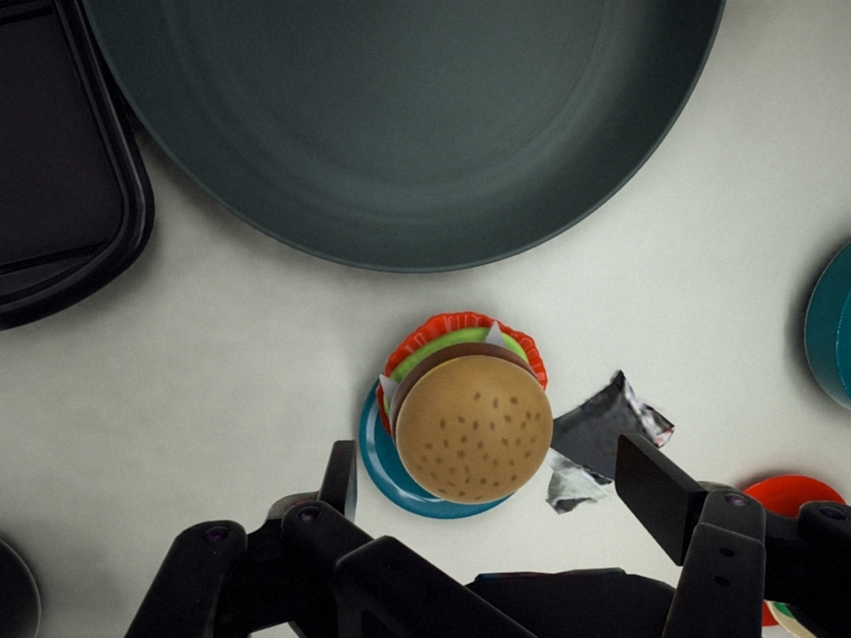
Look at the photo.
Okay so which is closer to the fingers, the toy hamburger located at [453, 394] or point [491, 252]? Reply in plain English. The closer one is the toy hamburger located at [453, 394].
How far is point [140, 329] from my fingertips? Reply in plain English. 17.9 cm away.
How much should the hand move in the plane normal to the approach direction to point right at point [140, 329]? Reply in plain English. To center point [140, 329] on the tool axis, the gripper moves 15.6 cm to the left and 2.6 cm up.
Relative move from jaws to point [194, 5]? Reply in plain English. 11.4 cm to the left, 16.9 cm up and 7.8 cm forward, relative to the hand.
